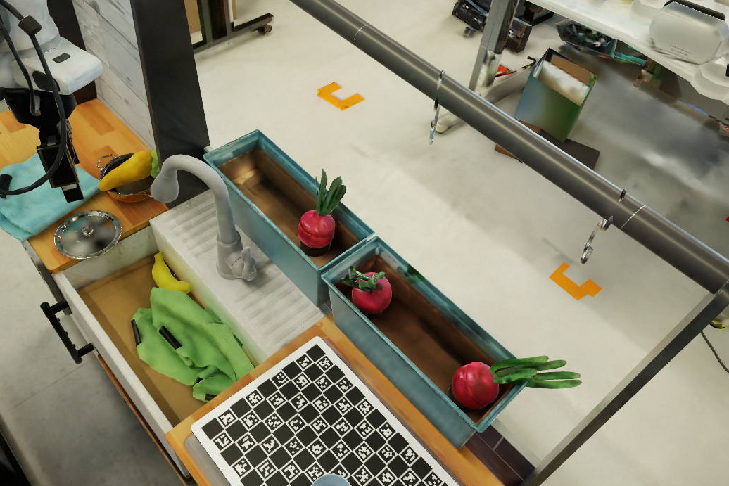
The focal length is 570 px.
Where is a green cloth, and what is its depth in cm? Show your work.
Position in the image: (200, 351)
Endpoints: (169, 376), (213, 312)
Size in the image = √((213 - 169)² + (376 - 312)²) = 78 px
Actual size ≈ 11.9 cm
Distance = focal length · actual size / size in the image = 570 · 11.9 / 78 = 87.0 cm
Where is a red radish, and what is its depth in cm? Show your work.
Position in the image: (474, 395)
Endpoints: (453, 390), (565, 364)
Size in the image = √((565 - 453)² + (390 - 364)²) = 115 px
Actual size ≈ 13.0 cm
Distance = focal length · actual size / size in the image = 570 · 13.0 / 115 = 64.4 cm
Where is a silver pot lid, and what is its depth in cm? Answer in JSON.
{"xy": [95, 233], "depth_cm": 90.8}
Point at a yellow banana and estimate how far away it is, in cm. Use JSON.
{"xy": [160, 269], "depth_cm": 96.0}
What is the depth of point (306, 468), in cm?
67.3
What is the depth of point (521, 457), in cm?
66.3
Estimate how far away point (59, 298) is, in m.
1.074
